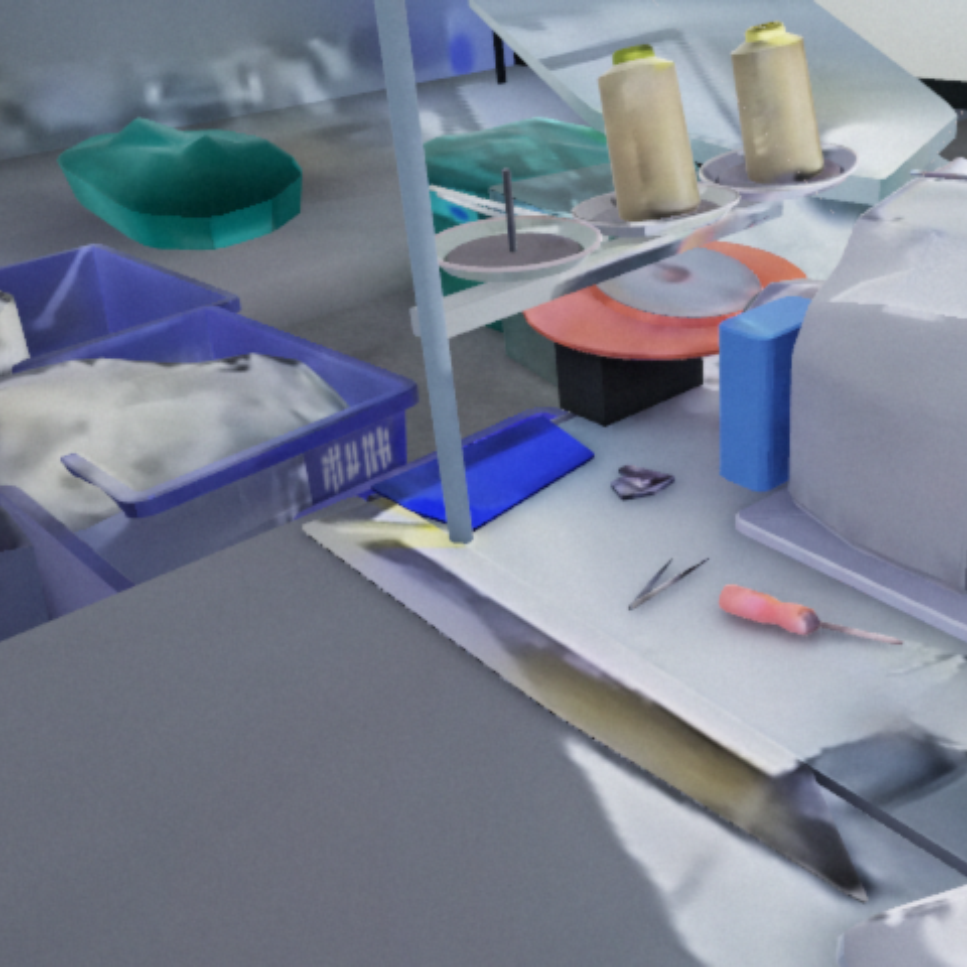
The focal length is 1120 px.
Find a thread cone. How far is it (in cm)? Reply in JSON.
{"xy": [639, 152], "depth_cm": 83.8}
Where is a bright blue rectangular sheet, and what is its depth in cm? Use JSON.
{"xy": [494, 486], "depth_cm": 89.2}
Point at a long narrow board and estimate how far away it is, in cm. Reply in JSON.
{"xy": [581, 677], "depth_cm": 67.3}
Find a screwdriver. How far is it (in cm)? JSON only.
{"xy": [752, 601], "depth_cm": 70.5}
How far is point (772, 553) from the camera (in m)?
0.785
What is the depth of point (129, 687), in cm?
69.8
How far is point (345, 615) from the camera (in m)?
0.753
